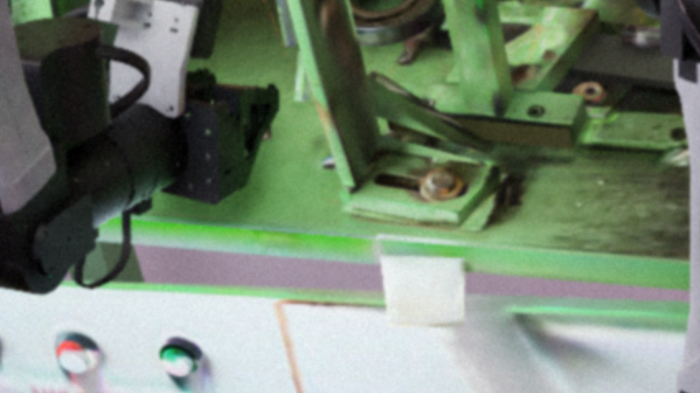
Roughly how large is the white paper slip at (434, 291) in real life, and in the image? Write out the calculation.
Physical size ≈ 5.0 cm
Opposite edges: (384, 291), (463, 291)
Size in pixels = 463 - 384 = 79 px
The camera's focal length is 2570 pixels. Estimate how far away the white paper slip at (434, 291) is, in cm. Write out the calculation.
Distance = focal length * physical size / size in pixels = 2570 * 5.0 / 79 = 162.7 cm
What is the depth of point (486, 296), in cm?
163.2
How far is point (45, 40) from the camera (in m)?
1.475
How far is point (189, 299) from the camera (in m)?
1.693
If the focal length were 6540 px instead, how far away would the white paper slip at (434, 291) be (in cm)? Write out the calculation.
Distance = focal length * physical size / size in pixels = 6540 * 5.0 / 79 = 413.9 cm
